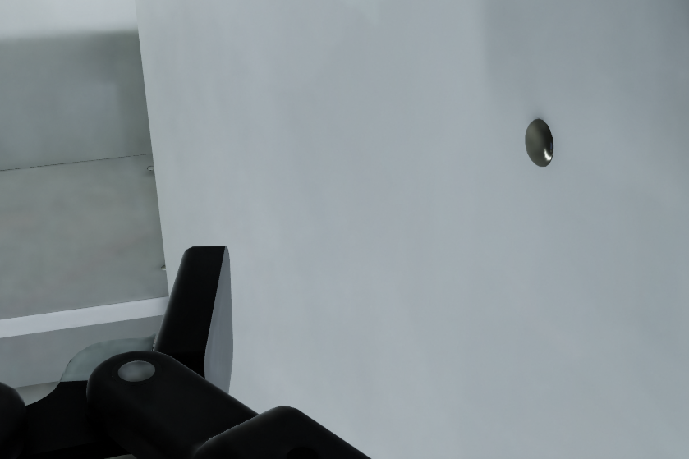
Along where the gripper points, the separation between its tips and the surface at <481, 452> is 1.8 centimeters.
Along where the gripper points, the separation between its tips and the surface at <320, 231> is 12.6 centimeters.
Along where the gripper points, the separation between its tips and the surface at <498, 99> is 1.3 centimeters.
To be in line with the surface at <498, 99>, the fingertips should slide 0.6 centimeters right.
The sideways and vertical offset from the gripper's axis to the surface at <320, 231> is 2.4 centimeters left and 4.6 centimeters down.
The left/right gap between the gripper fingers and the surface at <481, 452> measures 0.9 centimeters right.
